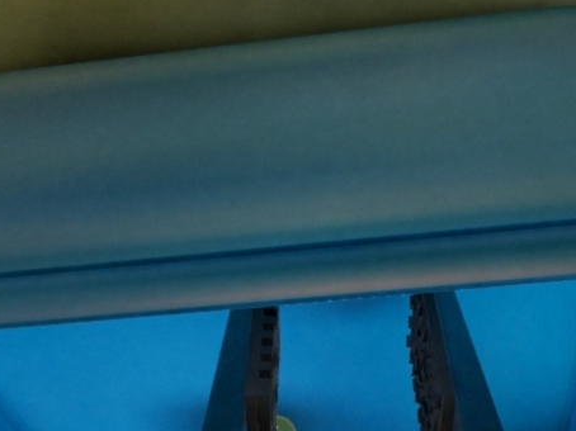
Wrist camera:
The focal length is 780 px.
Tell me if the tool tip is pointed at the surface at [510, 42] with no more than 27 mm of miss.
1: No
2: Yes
1
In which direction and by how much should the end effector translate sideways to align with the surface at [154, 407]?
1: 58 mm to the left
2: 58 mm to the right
1
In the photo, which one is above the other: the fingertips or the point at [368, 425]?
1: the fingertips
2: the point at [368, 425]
1
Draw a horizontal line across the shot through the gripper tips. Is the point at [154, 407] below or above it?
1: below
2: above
1
